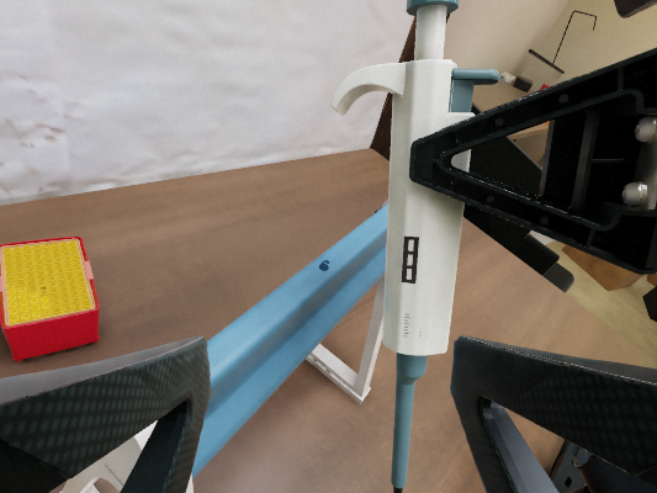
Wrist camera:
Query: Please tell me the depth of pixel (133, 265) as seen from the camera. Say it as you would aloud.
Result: Five hundred thirty-nine millimetres
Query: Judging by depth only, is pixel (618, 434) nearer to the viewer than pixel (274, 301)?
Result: Yes
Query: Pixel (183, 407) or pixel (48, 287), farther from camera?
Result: Pixel (48, 287)
